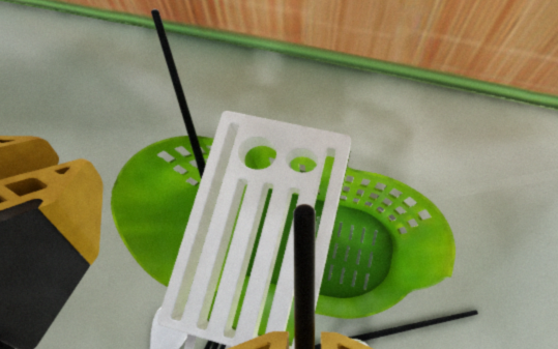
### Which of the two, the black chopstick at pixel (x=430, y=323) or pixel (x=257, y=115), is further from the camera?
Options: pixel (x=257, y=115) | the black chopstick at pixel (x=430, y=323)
pixel (x=257, y=115)

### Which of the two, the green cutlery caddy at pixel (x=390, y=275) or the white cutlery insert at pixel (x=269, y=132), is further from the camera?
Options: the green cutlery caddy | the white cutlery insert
the green cutlery caddy

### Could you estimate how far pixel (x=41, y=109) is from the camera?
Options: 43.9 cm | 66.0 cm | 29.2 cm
43.9 cm

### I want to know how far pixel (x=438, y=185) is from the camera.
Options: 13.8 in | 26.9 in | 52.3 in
13.8 in

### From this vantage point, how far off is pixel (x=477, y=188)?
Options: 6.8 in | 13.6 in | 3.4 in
13.6 in

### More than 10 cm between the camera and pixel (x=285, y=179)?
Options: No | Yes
Yes

